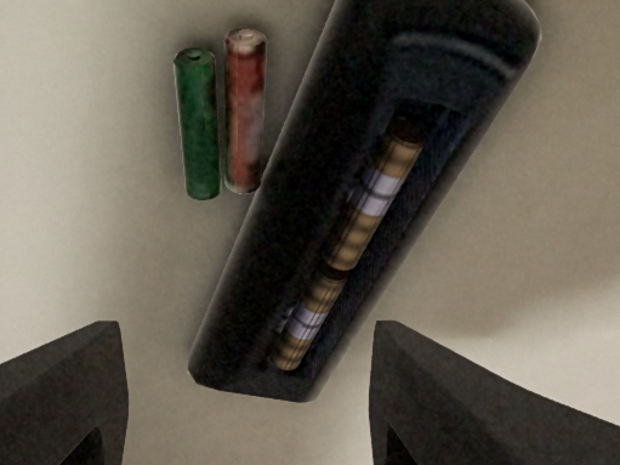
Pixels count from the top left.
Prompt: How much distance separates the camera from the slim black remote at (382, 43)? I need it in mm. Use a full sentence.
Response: The slim black remote at (382, 43) lies at roughly 166 mm from the camera.

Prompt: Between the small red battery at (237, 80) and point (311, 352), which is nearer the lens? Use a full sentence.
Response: Looking at point (311, 352) and the small red battery at (237, 80), what sits nearer the lens is the small red battery at (237, 80).

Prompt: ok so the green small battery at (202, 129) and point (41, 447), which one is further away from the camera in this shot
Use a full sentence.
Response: Checking the green small battery at (202, 129) against point (41, 447), the farther from the camera turns out to be the green small battery at (202, 129).

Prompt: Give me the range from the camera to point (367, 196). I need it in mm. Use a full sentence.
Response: From the viewpoint of this photo, point (367, 196) is 198 mm away.

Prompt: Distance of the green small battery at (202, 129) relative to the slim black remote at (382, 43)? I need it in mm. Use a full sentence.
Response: The direct distance between the slim black remote at (382, 43) and the green small battery at (202, 129) works out to 52 mm.

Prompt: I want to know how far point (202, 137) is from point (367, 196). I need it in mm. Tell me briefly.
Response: The straight-line distance between point (202, 137) and point (367, 196) is 47 mm.

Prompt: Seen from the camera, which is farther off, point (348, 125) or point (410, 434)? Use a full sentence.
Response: Depth comparison of point (348, 125) and point (410, 434): the farther is point (348, 125).

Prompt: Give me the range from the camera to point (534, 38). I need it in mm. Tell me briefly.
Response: The camera's distance to point (534, 38) comes out to 173 mm.

